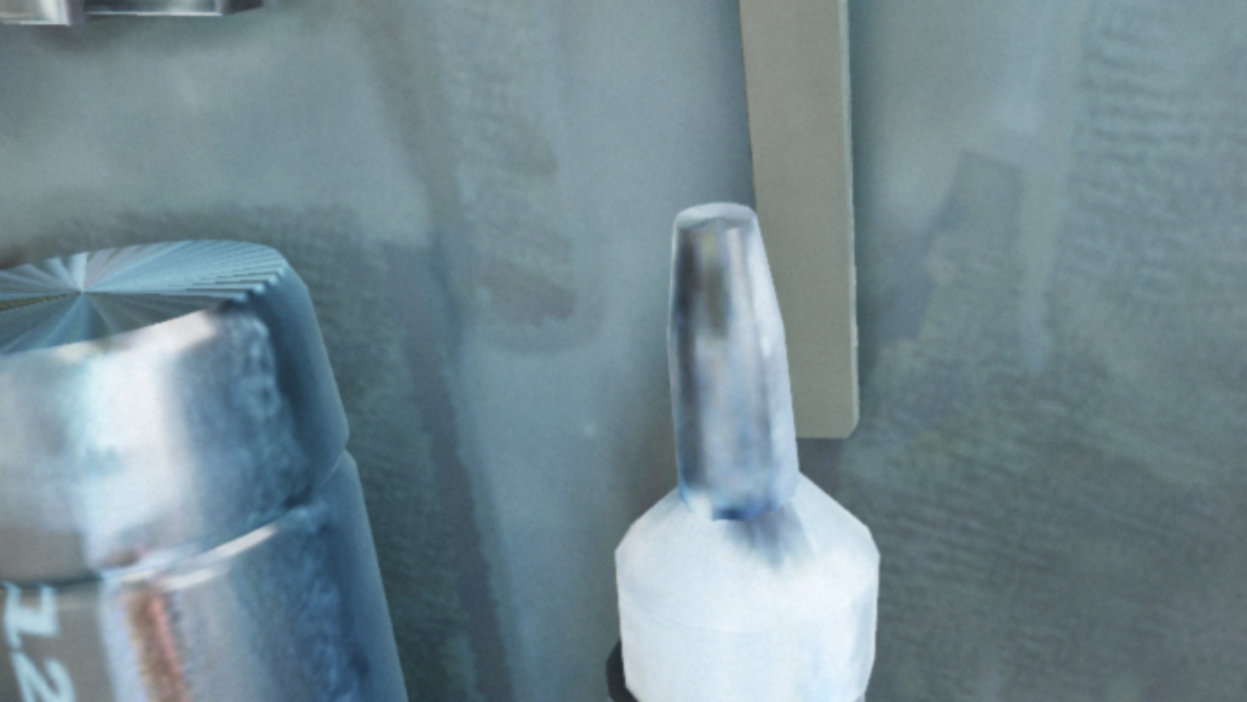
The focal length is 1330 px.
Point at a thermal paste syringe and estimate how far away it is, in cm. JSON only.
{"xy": [744, 666], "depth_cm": 8.2}
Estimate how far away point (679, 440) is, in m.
0.083
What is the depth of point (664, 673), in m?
0.084
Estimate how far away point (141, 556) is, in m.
0.120
